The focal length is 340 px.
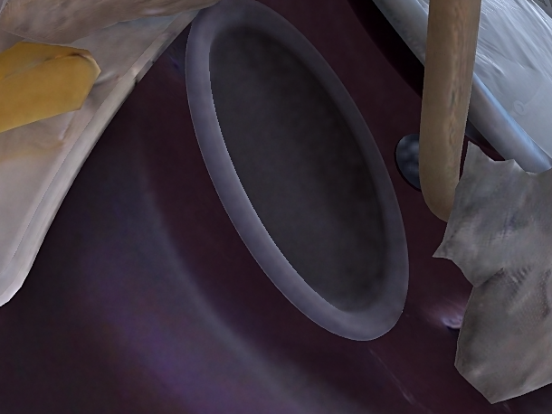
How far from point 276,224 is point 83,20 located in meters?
0.073

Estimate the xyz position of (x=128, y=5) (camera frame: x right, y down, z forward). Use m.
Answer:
(-0.036, -0.047, 0.065)

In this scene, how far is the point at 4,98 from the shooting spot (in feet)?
0.216

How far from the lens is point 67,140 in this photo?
0.254 ft

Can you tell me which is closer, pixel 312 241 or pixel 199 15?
pixel 199 15

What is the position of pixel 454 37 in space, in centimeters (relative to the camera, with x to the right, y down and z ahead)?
(4.7, -4.3, 7.1)

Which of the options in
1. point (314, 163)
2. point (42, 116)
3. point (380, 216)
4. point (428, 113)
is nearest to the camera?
point (42, 116)

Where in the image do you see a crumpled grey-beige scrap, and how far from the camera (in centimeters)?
(528, 277), 7.9 centimeters

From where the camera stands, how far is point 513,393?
0.076 metres

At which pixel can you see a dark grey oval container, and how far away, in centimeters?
(259, 164), 9.1 centimeters

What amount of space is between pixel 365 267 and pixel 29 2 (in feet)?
0.449

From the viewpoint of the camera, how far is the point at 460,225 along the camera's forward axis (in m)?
0.084

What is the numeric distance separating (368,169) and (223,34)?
106 mm

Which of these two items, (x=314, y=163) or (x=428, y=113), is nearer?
(x=428, y=113)

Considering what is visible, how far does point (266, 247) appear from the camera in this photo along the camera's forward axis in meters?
0.068

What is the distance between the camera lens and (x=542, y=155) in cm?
10.4

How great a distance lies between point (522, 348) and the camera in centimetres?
7.7

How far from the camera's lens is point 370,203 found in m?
0.157

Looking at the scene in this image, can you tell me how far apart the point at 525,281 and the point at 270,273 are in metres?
0.076
